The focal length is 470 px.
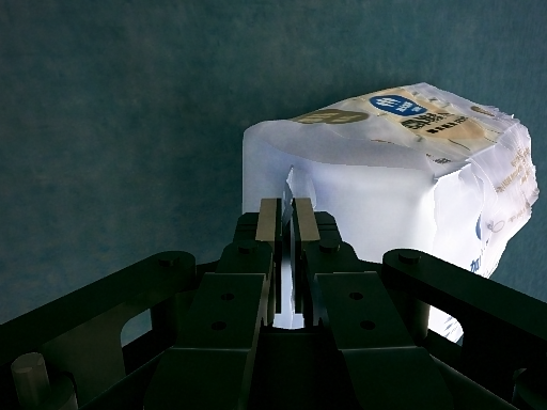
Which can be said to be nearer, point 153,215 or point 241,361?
point 241,361

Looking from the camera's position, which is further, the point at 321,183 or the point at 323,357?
the point at 321,183

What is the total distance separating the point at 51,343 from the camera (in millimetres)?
83

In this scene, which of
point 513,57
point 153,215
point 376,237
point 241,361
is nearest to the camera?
point 241,361

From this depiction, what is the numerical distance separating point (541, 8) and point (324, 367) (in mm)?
483

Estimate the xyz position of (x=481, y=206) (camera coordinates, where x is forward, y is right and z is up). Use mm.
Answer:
(175, 77, -1)

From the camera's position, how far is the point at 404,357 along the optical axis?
0.215ft

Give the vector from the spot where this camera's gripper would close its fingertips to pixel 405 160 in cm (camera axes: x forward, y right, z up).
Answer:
(1.0, 4.2, 2.5)

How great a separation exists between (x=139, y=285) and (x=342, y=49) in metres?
0.262

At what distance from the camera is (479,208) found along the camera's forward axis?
174 millimetres

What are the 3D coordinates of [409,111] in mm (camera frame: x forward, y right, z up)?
(260, 75, 51)

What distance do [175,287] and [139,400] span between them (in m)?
0.037

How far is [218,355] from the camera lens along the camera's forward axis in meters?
0.067

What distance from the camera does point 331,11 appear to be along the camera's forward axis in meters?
0.305

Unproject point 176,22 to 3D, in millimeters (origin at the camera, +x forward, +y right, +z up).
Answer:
(251, -51, 96)

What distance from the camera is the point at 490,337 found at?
0.089 m

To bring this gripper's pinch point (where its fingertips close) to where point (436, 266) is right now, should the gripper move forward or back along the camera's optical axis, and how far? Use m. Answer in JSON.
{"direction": "back", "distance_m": 0.048}

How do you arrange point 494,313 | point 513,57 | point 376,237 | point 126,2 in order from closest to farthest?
point 494,313, point 376,237, point 126,2, point 513,57

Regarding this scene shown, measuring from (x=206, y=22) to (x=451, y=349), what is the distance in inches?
8.49

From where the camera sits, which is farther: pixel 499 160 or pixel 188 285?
pixel 499 160

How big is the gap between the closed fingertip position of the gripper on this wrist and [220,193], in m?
0.148

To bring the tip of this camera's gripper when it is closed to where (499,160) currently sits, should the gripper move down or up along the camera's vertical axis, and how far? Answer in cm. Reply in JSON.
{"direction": "up", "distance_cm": 3.1}

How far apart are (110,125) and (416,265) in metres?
0.190

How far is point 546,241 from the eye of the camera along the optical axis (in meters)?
0.592

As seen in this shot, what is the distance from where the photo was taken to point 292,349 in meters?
0.081

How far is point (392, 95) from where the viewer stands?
284 millimetres

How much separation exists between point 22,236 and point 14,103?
66mm
